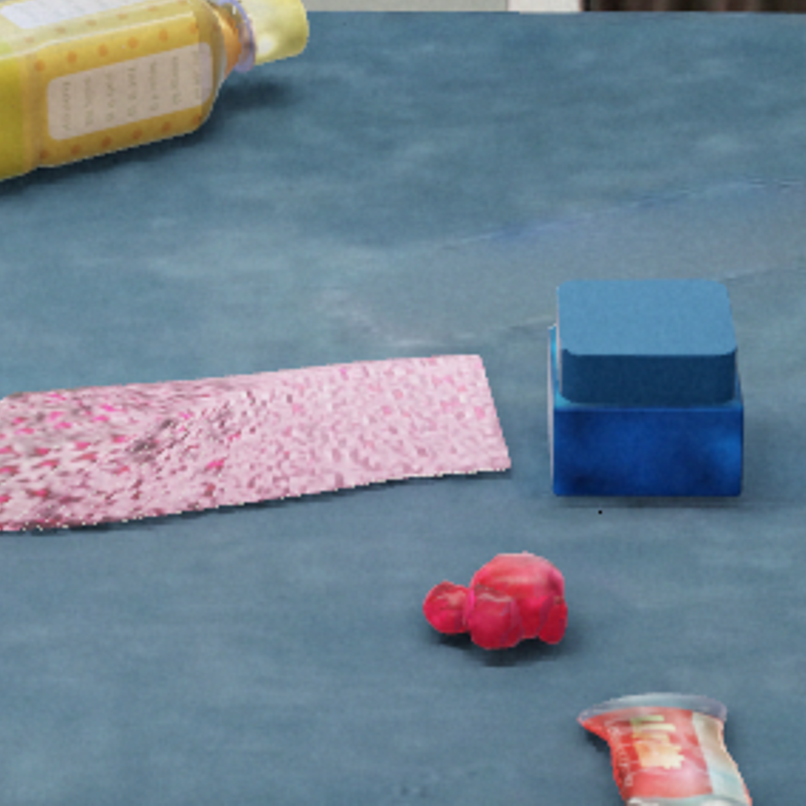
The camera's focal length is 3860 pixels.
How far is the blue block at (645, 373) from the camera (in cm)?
136.4
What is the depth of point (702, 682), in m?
1.185
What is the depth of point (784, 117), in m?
1.579
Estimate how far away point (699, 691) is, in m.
1.181
